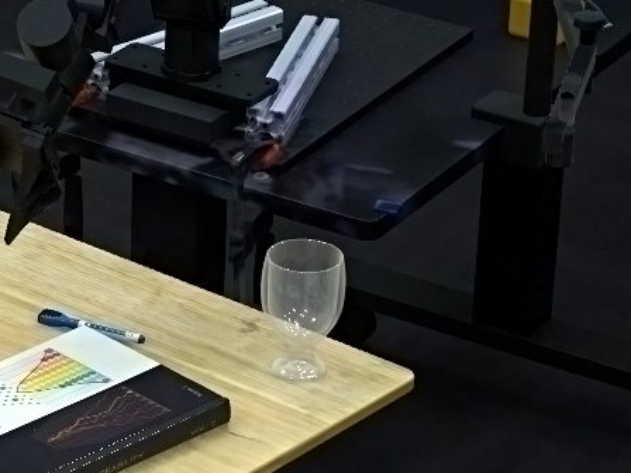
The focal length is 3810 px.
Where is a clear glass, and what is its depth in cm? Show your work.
Pixel: (304, 313)
Edges: (303, 239), (303, 382)
Size in pixels = 382 - 239 = 143 px
Real size ≈ 14.8 cm
Depth = focal length · real size / size in pixels = 3810 · 14.8 / 143 = 394.3 cm
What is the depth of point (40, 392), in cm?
385.7
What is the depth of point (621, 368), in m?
5.237
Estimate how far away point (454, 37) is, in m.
4.571
